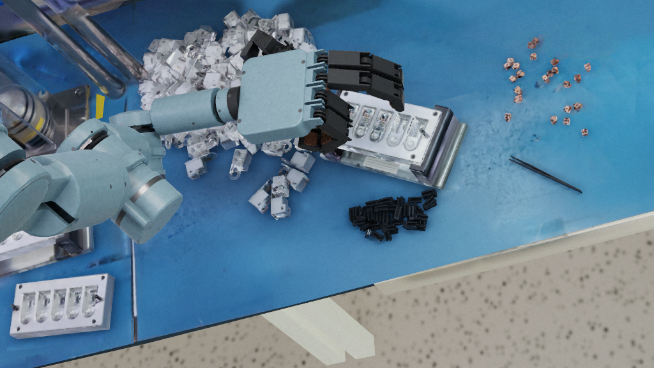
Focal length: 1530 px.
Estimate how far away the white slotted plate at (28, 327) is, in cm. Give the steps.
Actual size ≈ 8.0 cm
Opposite edges: (59, 278), (65, 334)
Size in the image = √((65 − 59)² + (334 − 278)²) = 56 px
Distance = focal length × actual size ÷ size in the image = 1530 × 8.0 ÷ 56 = 218.6 cm
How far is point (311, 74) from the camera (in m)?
1.850
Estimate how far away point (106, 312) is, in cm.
210.0
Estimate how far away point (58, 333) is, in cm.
212.8
